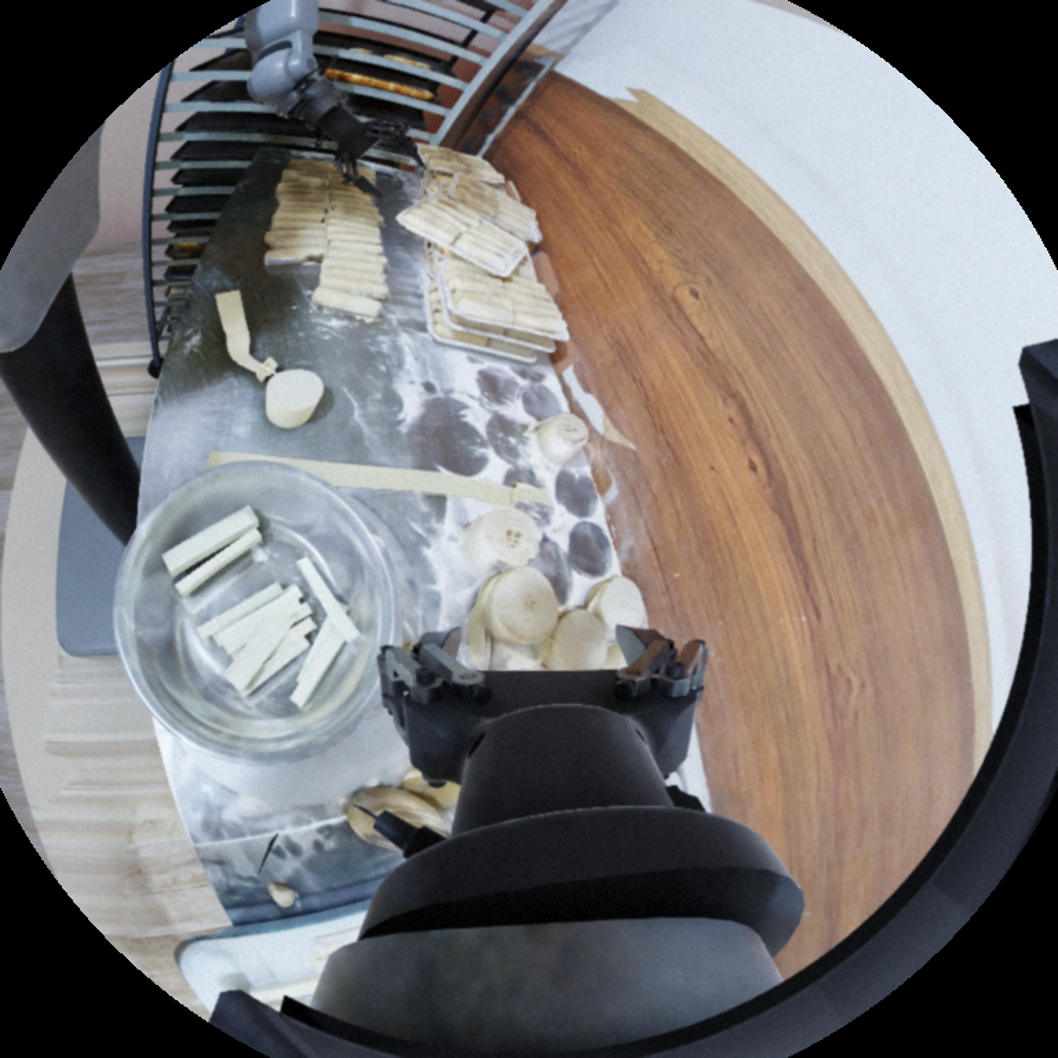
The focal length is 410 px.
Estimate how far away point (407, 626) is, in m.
0.386
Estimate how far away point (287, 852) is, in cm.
23.4
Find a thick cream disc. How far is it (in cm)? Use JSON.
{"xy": [520, 606], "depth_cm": 42.5}
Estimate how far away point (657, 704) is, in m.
0.110
